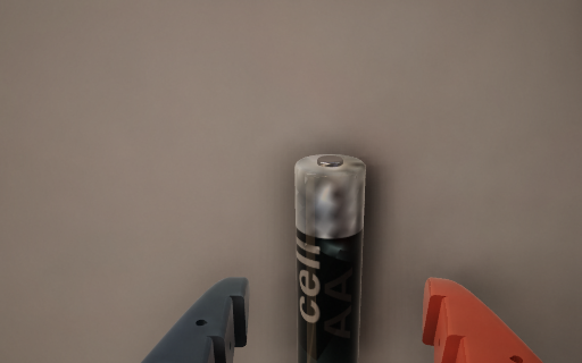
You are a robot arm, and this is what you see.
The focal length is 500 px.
1. How far off is point <563, 230> from whoever took this picture? Tell me briefly.
Point <563, 230> sits 10.9 centimetres from the camera.
2. Estimate the camera's range to point <124, 345>. Use a full sentence.
From the look of it, point <124, 345> is 12.5 centimetres from the camera.
3. How far is point <84, 356> from me, looking through this camera? Tell me briefly.
The camera depth at point <84, 356> is 12.7 centimetres.
4. Estimate the distance from the camera to point <375, 210>. Use a full sentence.
From the look of it, point <375, 210> is 10.9 centimetres from the camera.
5. Depth of point <574, 202> from the viewer? Use a full sentence.
The estimated depth of point <574, 202> from the camera is 10.6 centimetres.
6. depth of point <383, 361>
Tell me briefly.
Point <383, 361> sits 12.2 centimetres from the camera.
